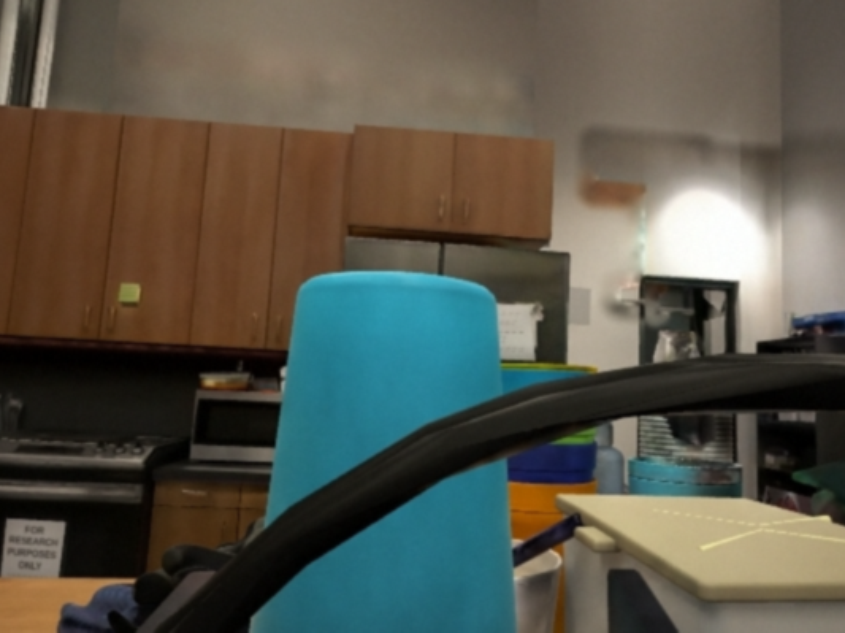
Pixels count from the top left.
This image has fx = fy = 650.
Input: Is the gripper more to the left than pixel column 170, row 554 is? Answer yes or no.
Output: no
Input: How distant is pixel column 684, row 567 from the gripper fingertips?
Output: around 10.3 cm
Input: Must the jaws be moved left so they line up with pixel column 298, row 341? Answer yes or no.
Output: yes
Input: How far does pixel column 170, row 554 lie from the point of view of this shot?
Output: around 43.5 cm
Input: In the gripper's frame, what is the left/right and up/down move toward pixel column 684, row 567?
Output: right 8.4 cm and down 1.9 cm
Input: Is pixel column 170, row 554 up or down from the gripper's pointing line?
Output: down
